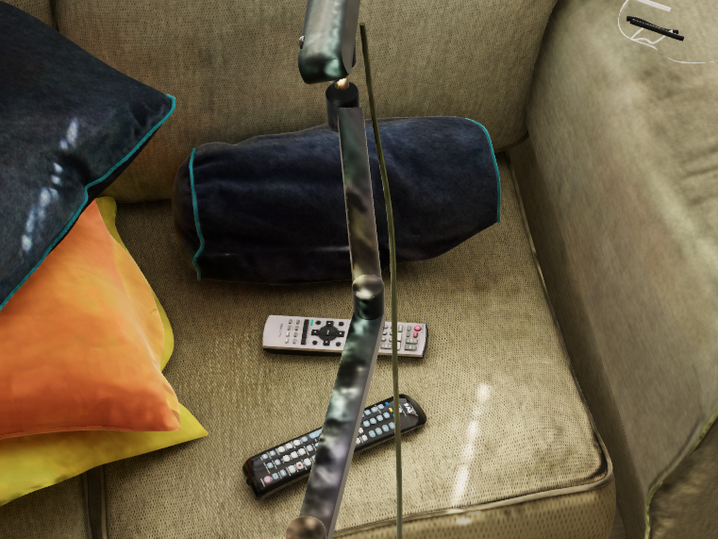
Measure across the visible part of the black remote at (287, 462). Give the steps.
True size ≈ 4.7 cm
Edge pixels: (278, 444), (297, 481)
Size in pixels = √((297 − 278)² + (481 − 444)²) = 42 px
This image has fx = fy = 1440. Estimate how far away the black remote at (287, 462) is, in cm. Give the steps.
Depth = focal length × true size ÷ size in pixels = 1440 × 4.7 ÷ 42 = 161.1 cm
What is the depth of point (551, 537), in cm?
163.6
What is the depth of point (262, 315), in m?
1.755
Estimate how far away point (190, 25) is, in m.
1.694
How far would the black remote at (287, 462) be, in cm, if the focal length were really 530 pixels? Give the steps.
Depth = focal length × true size ÷ size in pixels = 530 × 4.7 ÷ 42 = 59.3 cm
